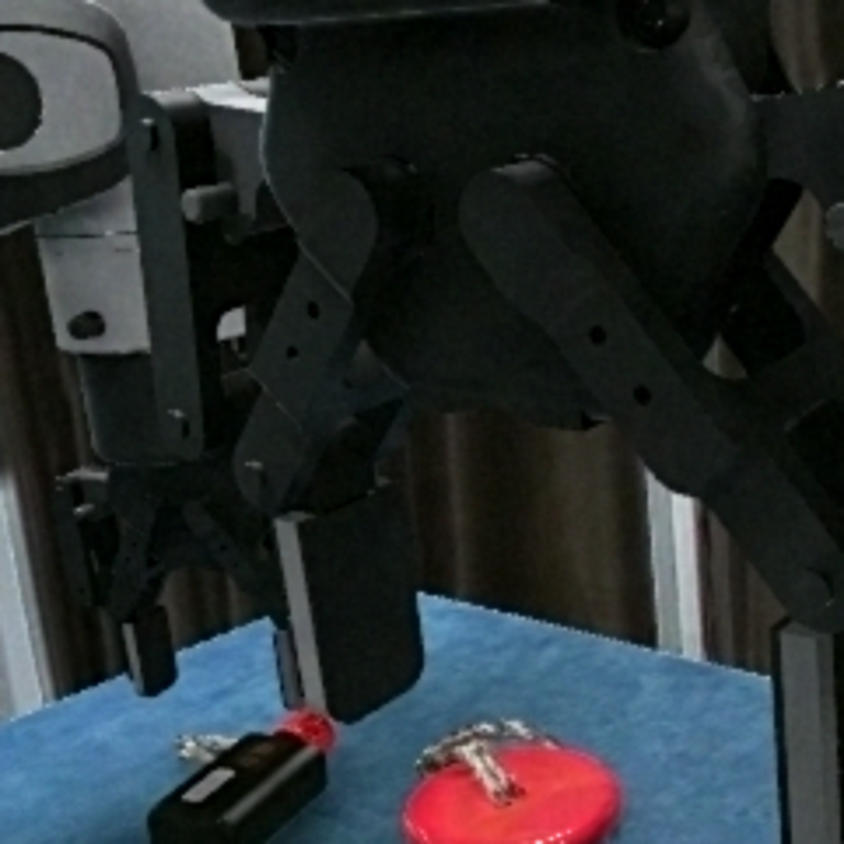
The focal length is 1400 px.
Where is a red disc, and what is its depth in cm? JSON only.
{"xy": [457, 796], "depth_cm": 62.7}
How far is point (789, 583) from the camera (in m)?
0.166
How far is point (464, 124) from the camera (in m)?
0.176
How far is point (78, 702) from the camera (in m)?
0.802
